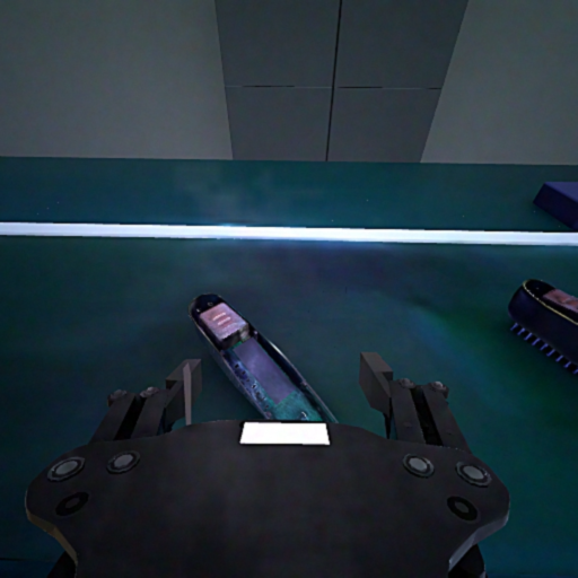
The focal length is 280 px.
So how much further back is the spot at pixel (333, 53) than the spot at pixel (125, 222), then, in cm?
33.5
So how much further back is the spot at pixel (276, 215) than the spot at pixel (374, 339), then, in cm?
21.2
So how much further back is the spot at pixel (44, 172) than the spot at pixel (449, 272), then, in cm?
27.8
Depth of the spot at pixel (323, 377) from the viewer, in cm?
27.8
